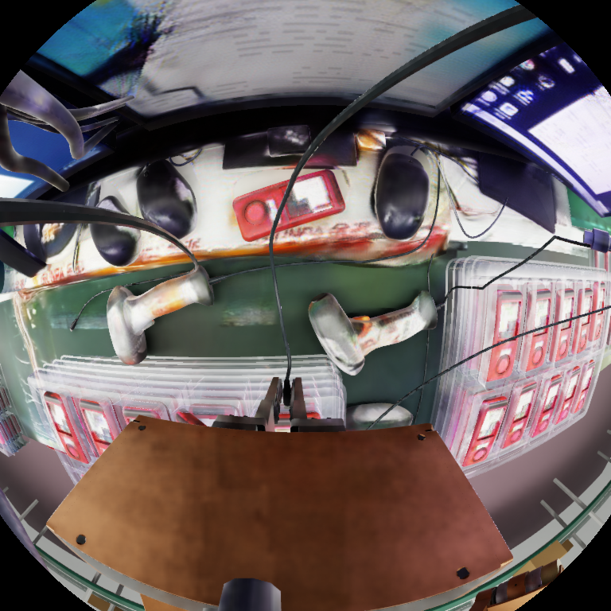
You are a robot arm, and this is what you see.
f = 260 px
In the image from the wrist camera, what shift lines the gripper up on the small orange box at x=367, y=137? I need it in m. Use signs: + is left and down.
(-0.08, -0.23)
how far is the hand from the black mouse at x=413, y=189 at the finger tips
I need it in m.
0.22
How far should you strafe to line up with the white scanner at x=139, y=313? I need it in m. Positive means left.
0.17
What left-right and up-down translation of the end effector aligns it with the small dark box at x=286, y=136, leaving depth alone? I need it in m. Positive means left and down.
(0.01, -0.23)
How far in front of the end effector tip, along its axis, is the small orange box at x=367, y=137? I need it in m.
0.10
